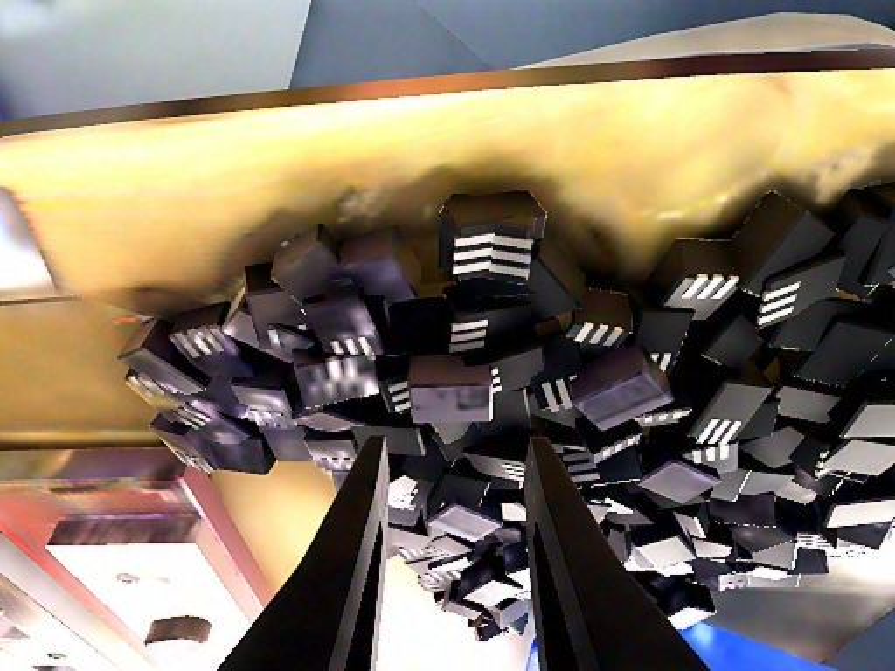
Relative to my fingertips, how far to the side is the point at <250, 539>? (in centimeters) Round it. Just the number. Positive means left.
7
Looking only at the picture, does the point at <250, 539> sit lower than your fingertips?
yes
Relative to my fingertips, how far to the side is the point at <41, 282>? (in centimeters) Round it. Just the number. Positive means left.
9
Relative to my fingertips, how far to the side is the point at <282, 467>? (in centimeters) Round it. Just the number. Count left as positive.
5
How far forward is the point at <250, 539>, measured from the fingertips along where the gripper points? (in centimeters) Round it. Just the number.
3
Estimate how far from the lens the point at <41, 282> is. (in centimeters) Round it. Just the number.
13
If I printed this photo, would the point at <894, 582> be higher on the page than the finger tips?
no
